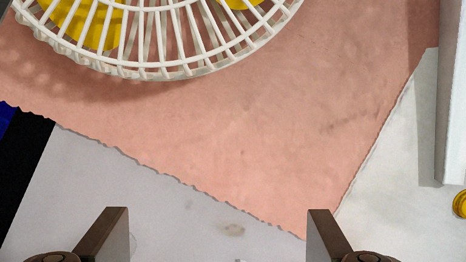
the white fan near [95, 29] L-R distance from jaws - left 5.5 centimeters
point [163, 177] offset from gripper (L/R) - left 3.4 centimeters
fingertip distance (point [449, 192]) - 17.3 centimeters
point [205, 185] forward offset from the jaw tips along the gripper's pointing direction - 10.8 centimeters
